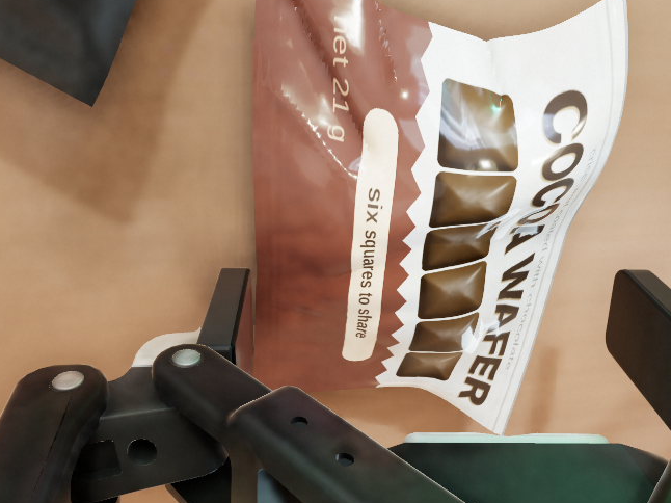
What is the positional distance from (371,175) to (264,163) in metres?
0.024

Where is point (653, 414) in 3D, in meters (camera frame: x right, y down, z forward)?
(0.110, 0.056, 0.232)

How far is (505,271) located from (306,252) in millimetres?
43

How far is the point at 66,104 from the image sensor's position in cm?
13.6

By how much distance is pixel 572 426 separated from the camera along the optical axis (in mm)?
222

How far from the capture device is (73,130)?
0.138 m

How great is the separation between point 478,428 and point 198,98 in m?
0.133

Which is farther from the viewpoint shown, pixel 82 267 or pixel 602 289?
pixel 602 289

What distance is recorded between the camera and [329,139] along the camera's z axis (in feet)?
0.449

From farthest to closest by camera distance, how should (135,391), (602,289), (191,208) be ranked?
(602,289)
(191,208)
(135,391)

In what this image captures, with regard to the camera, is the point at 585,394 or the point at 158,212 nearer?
the point at 158,212

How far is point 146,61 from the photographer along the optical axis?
0.137 m

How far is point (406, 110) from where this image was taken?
13.4 cm

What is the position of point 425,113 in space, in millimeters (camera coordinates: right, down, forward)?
(18, -28, 133)

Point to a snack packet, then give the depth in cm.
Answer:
[367, 117], 13.7 cm

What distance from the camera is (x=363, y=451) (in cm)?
8.4

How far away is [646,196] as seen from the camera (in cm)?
19.3

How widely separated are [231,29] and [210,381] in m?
0.077
